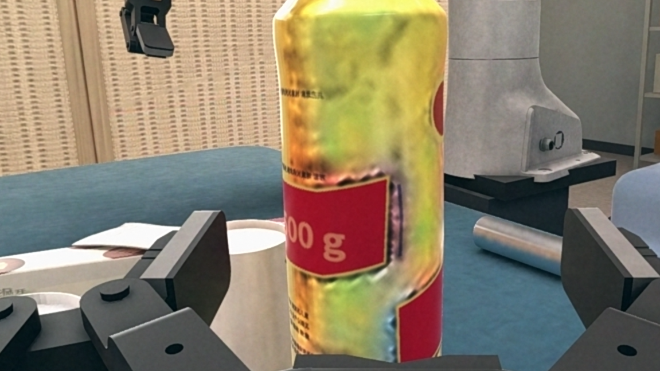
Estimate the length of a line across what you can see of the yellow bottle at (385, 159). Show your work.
True size ≈ 5.6 cm
Endpoints: (282, 165), (443, 157)
Size in pixels = √((443 − 282)² + (165 − 157)²) = 161 px
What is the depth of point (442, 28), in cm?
19.3
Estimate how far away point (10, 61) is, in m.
1.151
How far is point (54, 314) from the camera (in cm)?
10.9
